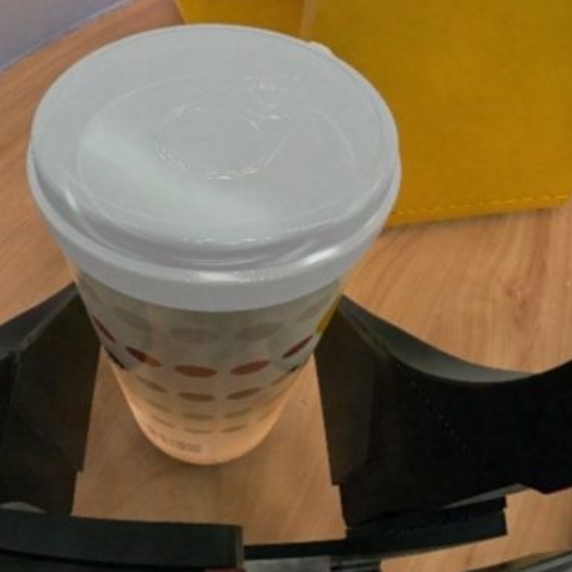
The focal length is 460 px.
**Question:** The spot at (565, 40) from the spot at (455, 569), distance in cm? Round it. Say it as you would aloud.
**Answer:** Twenty-five centimetres.

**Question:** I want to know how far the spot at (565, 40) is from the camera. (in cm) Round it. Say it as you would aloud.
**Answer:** Seventeen centimetres.

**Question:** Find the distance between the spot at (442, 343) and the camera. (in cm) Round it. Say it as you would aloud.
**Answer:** Twenty-three centimetres.

